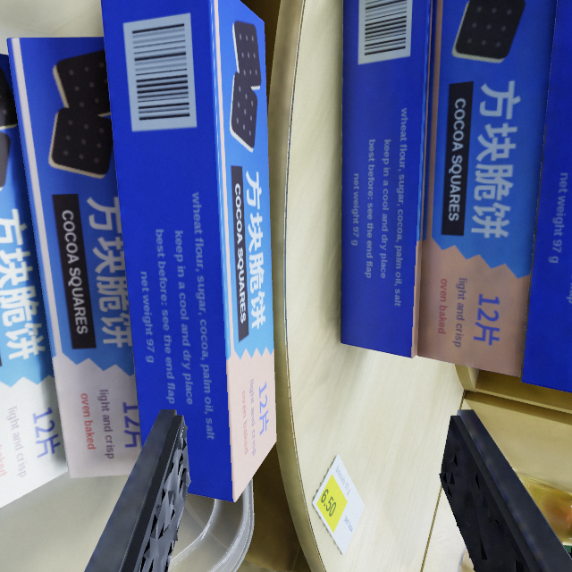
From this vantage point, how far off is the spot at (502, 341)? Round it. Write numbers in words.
twenty-four centimetres
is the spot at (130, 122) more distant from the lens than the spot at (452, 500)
yes
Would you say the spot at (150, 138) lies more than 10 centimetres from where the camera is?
yes
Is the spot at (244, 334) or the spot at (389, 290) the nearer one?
the spot at (244, 334)
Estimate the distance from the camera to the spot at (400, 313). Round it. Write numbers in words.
twenty-seven centimetres
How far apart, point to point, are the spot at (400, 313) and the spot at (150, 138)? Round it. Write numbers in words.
sixteen centimetres
